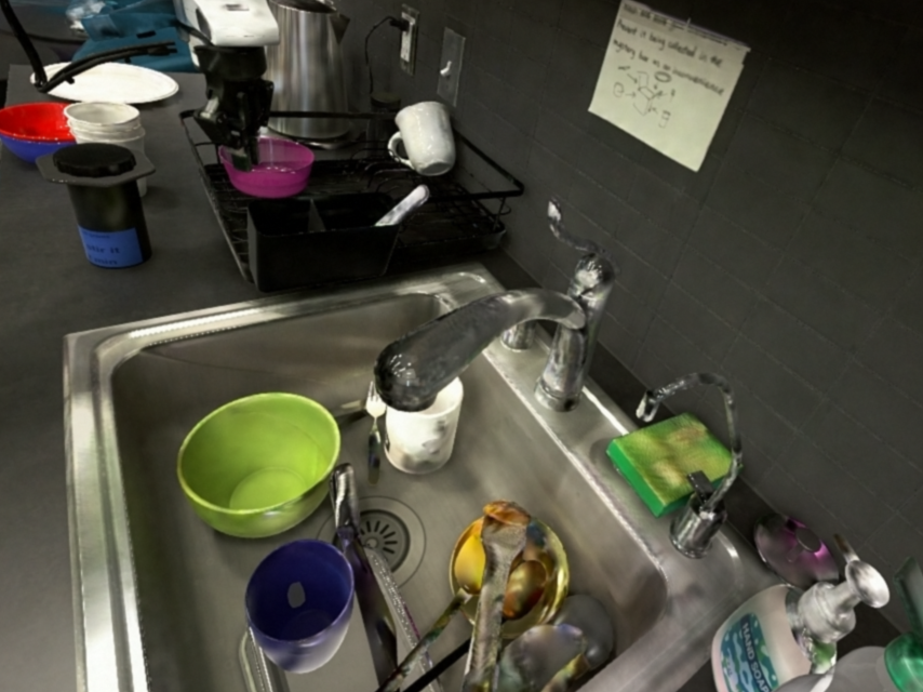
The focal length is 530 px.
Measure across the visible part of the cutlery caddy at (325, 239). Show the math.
Real span: about 10.5 cm
Edges: (323, 194), (328, 283)
Span in pixels = sqrt((328 - 323)^2 + (283 - 194)^2) = 89 px
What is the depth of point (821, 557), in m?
0.508
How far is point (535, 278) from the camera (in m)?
0.811
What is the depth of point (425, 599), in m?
0.532
